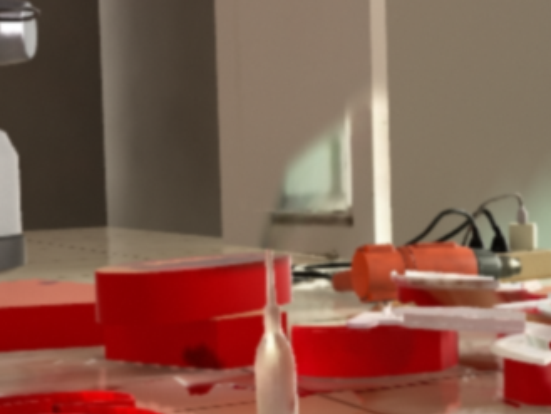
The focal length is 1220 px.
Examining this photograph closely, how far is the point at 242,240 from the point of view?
9.047ft

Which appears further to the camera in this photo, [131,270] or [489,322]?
[131,270]

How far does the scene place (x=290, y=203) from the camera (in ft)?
8.358

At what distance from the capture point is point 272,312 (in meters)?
0.872

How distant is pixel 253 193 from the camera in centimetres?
272.5

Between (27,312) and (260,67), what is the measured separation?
57.85 inches

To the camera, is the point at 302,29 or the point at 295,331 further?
the point at 302,29

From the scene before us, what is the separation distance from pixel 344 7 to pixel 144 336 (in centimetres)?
122.7

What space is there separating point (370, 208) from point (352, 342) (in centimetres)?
115.7

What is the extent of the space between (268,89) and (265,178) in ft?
0.631

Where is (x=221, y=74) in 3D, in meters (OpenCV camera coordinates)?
(-0.123, -0.304, 2.827)

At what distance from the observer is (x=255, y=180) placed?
106.82 inches

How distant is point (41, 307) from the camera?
4.172 feet

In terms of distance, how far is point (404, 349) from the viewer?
105.5 centimetres

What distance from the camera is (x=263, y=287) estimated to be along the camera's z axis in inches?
46.20

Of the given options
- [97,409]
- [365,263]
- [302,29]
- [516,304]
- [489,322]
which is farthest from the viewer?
[302,29]

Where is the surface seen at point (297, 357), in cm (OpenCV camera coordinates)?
(1.9, 13.2, 106.8)
